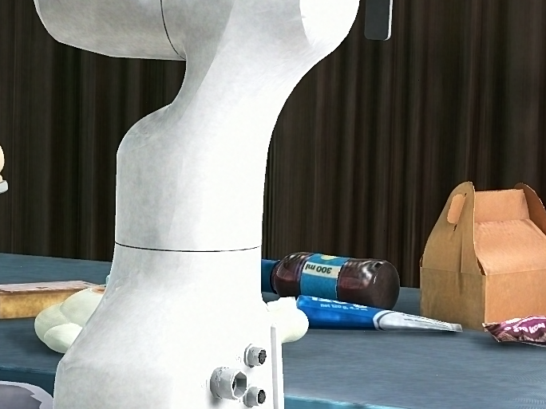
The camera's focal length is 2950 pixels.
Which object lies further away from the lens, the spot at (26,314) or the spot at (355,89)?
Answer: The spot at (355,89).
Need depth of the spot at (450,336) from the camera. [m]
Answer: 2.82 meters.
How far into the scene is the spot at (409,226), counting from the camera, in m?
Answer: 3.38 meters.
